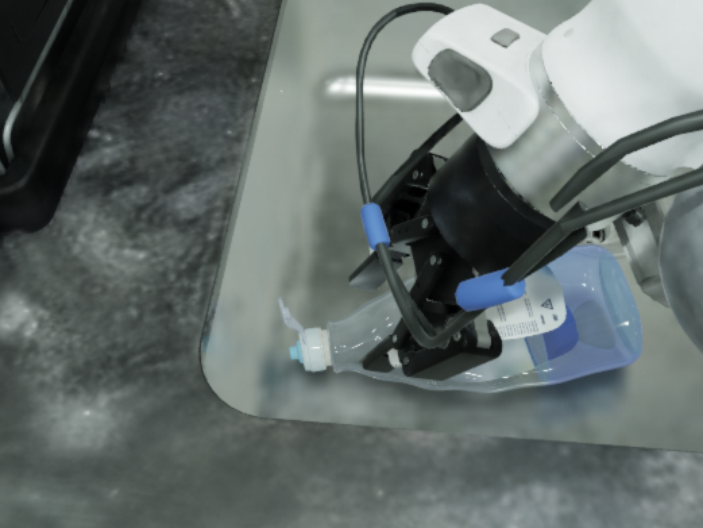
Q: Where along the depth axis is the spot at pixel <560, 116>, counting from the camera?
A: Around 323 mm
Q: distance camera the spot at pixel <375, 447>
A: Around 373 mm
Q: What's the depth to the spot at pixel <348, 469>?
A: Around 368 mm
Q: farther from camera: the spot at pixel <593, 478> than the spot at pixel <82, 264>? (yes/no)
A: No
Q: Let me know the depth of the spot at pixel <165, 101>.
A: Around 508 mm
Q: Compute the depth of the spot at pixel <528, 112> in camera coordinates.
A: Around 332 mm
